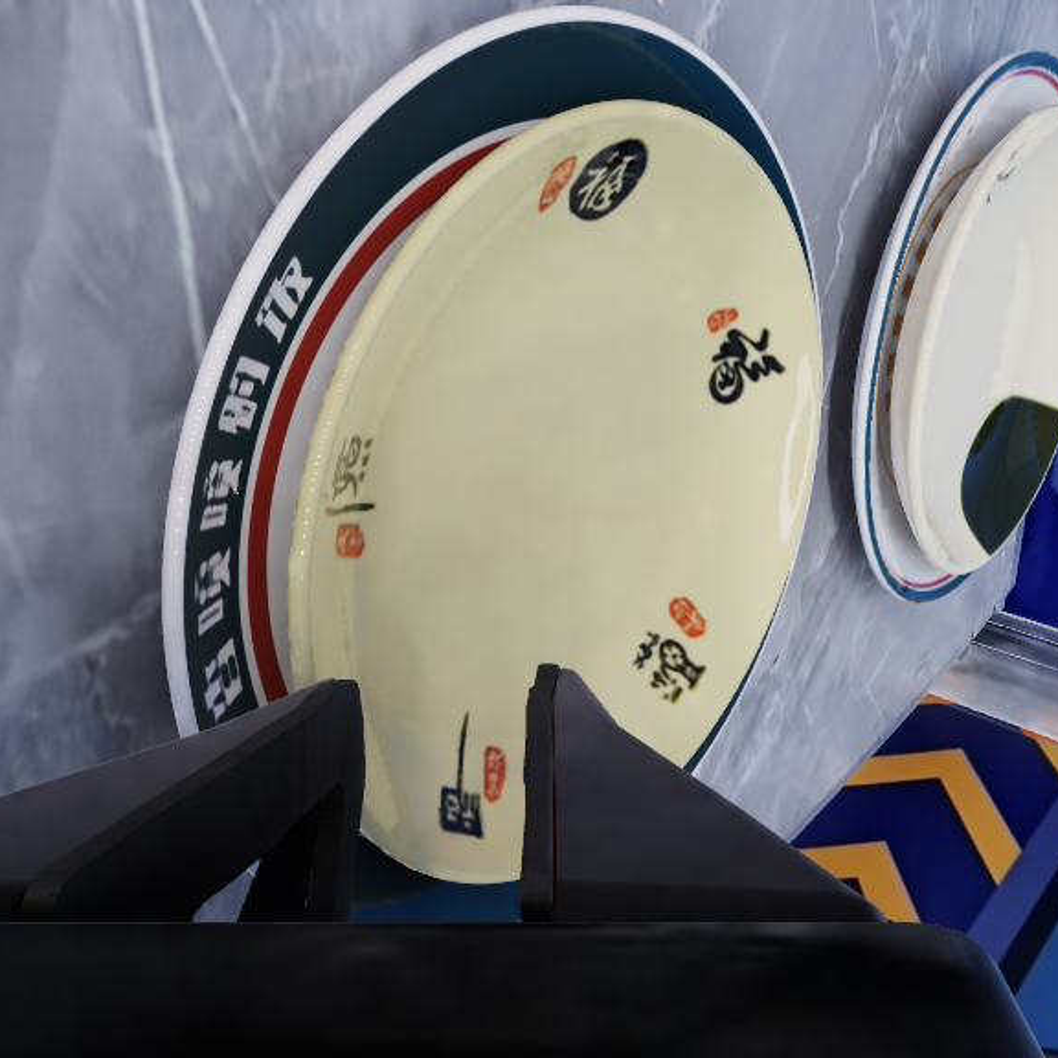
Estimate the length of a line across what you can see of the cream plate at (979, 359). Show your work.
Actual span ~ 14.4 cm
Edges: (937, 569), (1053, 105)
Span in pixels = sqrt((1053 - 937)**2 + (569 - 105)**2) = 478 px
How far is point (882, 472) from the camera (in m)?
0.342
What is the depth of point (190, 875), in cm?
7.6
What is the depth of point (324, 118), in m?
0.165
